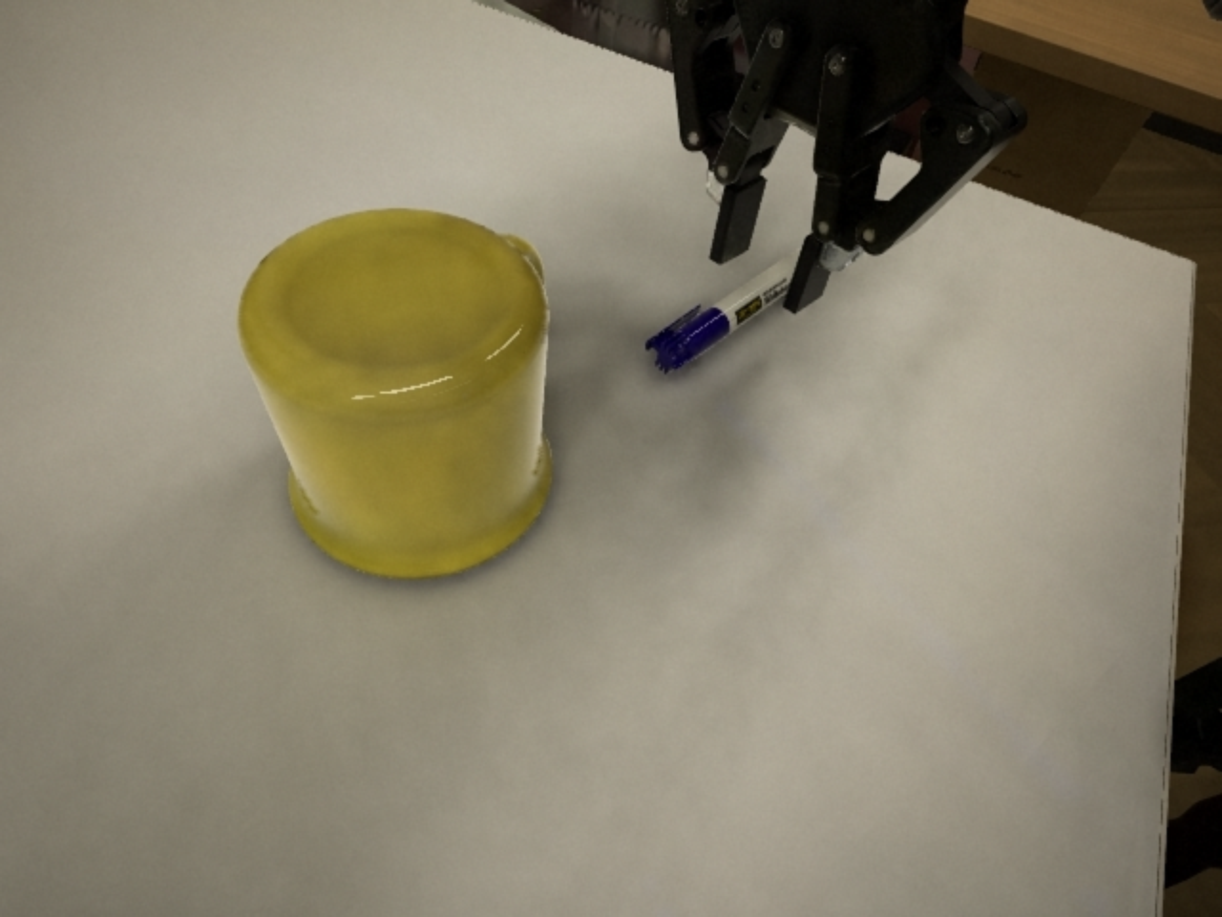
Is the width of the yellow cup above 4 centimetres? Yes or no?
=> Yes.
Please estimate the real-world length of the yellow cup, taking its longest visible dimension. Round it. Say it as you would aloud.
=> Twelve centimetres.
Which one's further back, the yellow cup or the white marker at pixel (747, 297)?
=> The white marker.
